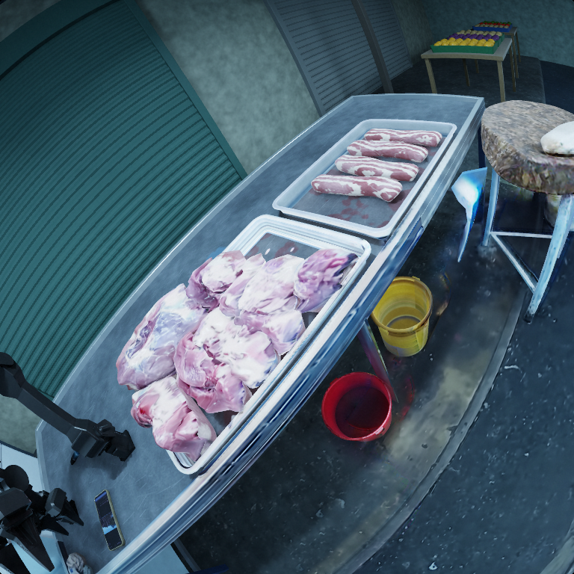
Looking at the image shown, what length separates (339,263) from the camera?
0.513m

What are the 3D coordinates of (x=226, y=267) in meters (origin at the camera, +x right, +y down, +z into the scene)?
(-0.142, -0.045, 0.648)

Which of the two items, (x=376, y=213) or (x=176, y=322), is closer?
(x=176, y=322)

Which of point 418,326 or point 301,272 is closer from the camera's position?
point 301,272

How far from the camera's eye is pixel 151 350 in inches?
21.63

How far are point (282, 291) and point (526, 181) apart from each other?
756 mm

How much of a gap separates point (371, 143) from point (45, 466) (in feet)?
5.588

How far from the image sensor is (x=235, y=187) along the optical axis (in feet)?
3.520

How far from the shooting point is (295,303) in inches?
20.41

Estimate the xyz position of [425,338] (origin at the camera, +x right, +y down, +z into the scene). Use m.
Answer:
(0.598, 0.224, 1.088)

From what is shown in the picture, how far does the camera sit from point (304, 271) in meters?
0.503

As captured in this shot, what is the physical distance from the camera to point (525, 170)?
533 millimetres

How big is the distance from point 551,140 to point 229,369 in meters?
1.023

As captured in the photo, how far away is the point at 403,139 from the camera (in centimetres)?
80.7

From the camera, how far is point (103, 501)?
456mm

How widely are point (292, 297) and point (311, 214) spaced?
28.0 centimetres

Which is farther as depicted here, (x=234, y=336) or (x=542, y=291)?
(x=542, y=291)
